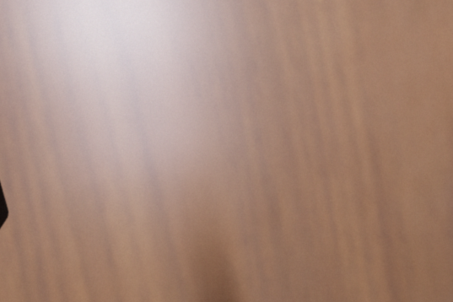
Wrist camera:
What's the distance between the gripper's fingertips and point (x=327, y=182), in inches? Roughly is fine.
About 4 inches
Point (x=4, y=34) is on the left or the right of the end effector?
Left
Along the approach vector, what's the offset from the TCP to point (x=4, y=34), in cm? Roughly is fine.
About 10 centimetres
